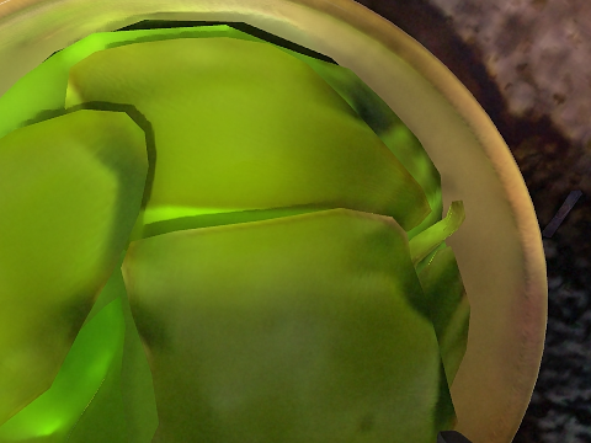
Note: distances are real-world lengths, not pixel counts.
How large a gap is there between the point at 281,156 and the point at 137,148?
0.072 ft

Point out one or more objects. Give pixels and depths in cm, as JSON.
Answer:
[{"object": "lettuce leaf", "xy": [63, 201], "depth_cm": 10.5}]

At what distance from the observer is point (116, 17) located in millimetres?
127

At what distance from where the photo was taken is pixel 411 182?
11.4 cm

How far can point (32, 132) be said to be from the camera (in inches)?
4.07

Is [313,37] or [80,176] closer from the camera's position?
[80,176]

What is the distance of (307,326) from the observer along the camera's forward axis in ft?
0.37

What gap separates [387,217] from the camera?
11.3 centimetres

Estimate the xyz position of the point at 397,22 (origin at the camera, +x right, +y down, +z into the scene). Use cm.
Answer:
(2.1, -4.2, 15.2)

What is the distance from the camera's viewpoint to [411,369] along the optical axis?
0.12 m

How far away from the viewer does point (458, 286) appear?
0.12 m

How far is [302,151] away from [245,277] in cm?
2.1

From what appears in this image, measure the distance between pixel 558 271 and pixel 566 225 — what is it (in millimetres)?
12

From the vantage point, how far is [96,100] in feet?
0.35

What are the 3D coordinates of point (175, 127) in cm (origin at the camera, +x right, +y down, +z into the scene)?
(-1.8, -1.4, 10.8)
